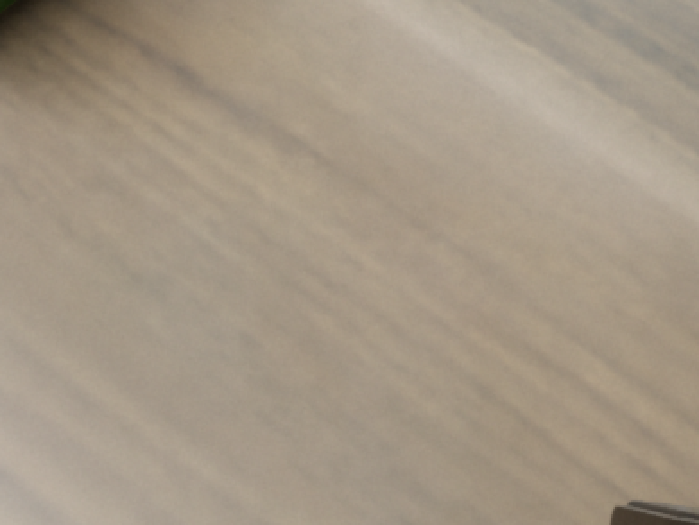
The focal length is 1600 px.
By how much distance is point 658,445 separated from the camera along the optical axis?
10.23 inches

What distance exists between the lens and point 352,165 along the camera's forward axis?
0.947 feet

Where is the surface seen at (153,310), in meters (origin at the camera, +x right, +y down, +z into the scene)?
(-0.033, 0.008, 0.271)

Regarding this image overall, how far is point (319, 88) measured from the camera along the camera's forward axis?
0.298m

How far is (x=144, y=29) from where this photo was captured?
1.002 feet

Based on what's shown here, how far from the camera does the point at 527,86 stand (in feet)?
0.983

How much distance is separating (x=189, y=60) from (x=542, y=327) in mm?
85

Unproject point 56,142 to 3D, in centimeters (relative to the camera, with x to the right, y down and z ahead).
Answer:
(-5.4, -2.2, 29.0)

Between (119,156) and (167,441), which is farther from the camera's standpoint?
(119,156)

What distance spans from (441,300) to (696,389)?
0.044 meters

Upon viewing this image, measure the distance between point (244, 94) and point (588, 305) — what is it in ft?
0.246

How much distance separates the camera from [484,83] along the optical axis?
0.984 feet

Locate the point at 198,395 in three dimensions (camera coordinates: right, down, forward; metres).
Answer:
(-0.025, 0.022, 0.262)

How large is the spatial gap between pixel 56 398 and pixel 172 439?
0.021m

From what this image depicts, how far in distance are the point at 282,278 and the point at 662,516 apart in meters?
0.156

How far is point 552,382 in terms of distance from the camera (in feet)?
0.871

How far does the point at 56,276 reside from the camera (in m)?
0.274

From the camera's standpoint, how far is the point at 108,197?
28.3 centimetres

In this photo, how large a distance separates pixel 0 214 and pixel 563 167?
0.101m
